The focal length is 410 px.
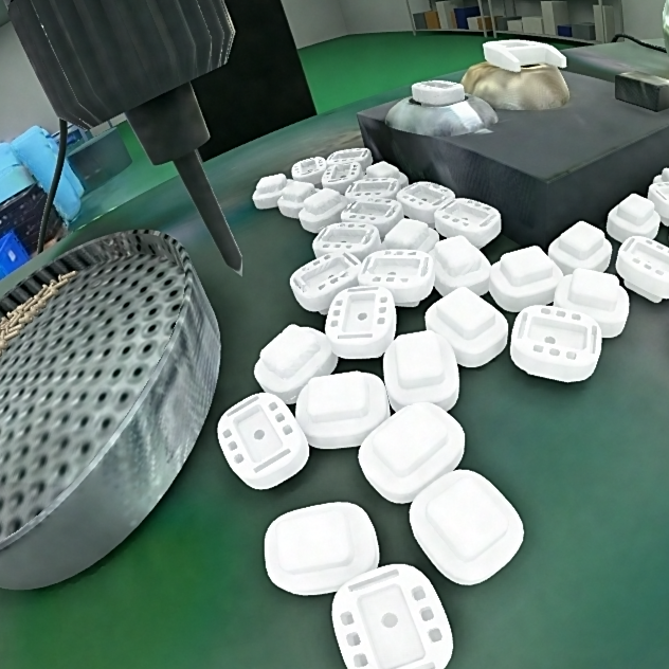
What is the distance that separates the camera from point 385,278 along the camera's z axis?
86 millimetres

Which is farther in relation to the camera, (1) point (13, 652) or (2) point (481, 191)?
(2) point (481, 191)

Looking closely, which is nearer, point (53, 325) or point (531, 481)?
point (531, 481)

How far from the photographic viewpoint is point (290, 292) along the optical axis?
4.23 inches

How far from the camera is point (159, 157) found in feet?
0.167

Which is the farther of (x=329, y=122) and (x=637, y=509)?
(x=329, y=122)

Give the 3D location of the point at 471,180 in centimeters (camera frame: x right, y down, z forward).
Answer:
(3.8, -4.1, 10.1)

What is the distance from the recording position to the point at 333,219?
122 millimetres

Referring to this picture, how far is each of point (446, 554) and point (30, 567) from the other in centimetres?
7.1

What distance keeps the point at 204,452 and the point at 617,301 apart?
0.288 feet

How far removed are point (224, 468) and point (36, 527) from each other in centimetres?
3.7

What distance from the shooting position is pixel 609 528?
0.048 meters

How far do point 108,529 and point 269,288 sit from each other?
0.242ft

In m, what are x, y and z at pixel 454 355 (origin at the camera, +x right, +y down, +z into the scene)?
(0.022, 0.004, 0.074)

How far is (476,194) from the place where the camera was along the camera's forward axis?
102 mm

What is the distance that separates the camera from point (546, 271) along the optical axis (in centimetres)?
7.8

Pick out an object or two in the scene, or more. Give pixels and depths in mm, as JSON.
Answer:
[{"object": "grey round tray", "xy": [72, 421], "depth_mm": 73}, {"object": "white cap", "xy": [477, 535], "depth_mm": 47}]

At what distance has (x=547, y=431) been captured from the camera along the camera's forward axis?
0.063 metres
